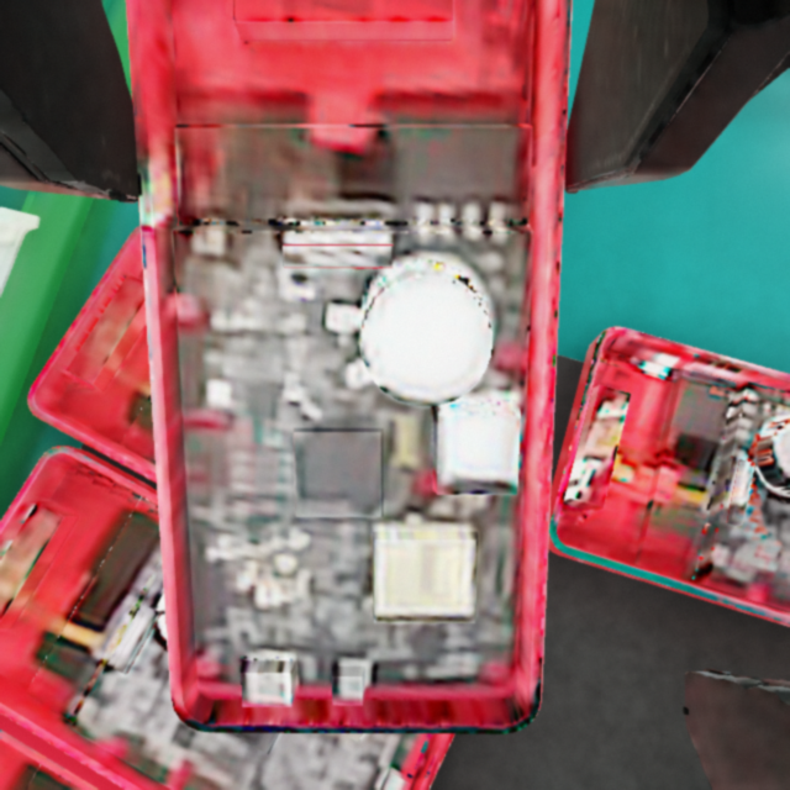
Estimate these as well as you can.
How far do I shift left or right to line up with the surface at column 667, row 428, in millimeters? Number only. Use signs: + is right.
83
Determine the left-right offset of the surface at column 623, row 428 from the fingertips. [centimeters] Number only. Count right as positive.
7.1
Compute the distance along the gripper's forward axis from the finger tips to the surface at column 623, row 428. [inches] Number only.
4.5
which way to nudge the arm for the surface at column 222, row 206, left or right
left
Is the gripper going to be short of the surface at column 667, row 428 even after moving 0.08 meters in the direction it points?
yes
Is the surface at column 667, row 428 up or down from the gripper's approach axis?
up
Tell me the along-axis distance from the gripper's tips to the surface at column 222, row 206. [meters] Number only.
0.039
